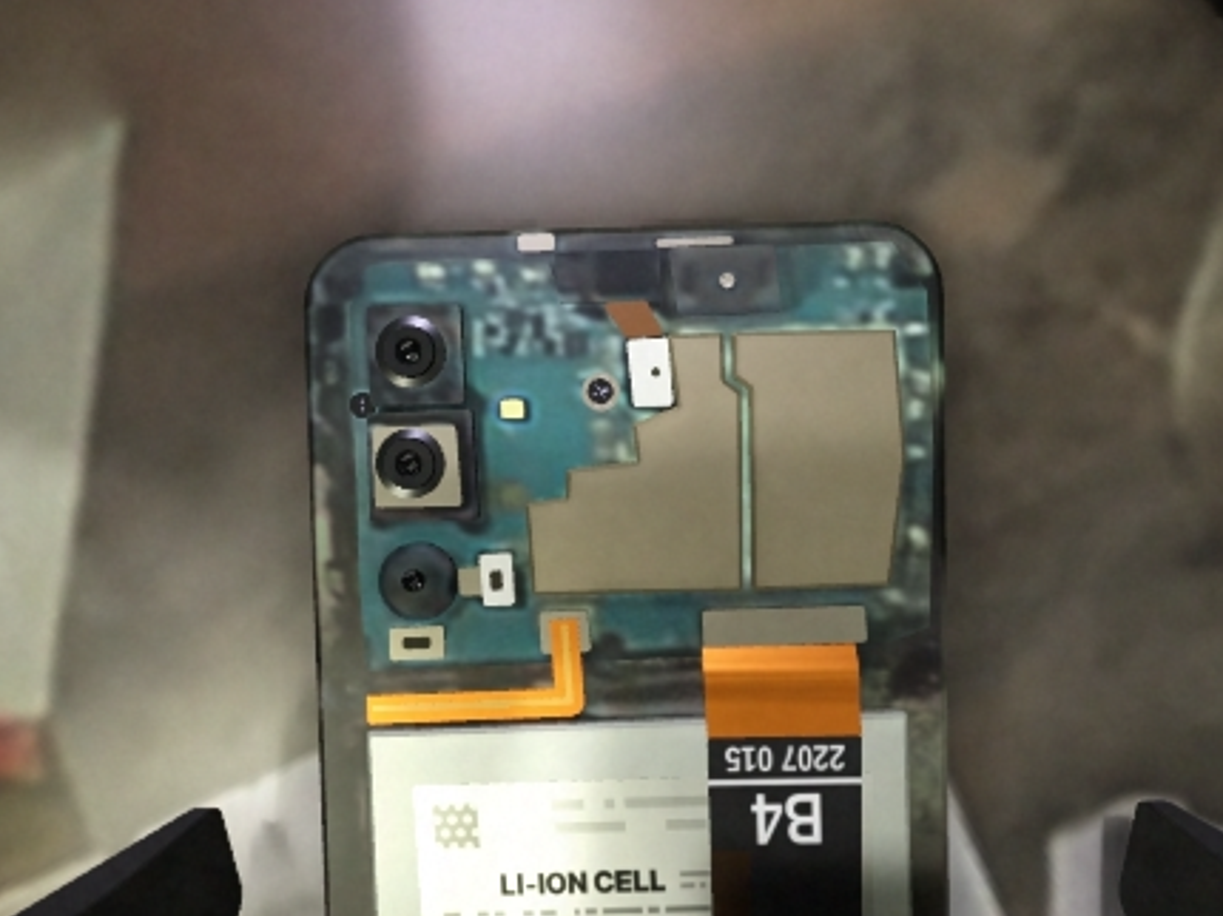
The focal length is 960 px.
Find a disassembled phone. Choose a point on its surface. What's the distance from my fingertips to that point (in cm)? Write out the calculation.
Where the fingertips would meet: pixel (670, 847), depth ~ 10.7 cm
Disassembled phone: pixel (567, 709), depth ~ 11.0 cm
Forward = object depth - fingertip depth = 11.0 - 10.7 = 0.3 cm
Right of the fingertips ~ -1.2 cm
Down from the fingertips ~ -1.4 cm
Total distance = sqrt(forward**2 + right**2 + down**2) = sqrt(0.3**2 + (-1.2)**2 + (-1.4)**2) = 1.9 cm
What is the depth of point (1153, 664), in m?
0.115
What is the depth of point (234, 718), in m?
0.119
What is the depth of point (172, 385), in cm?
11.7
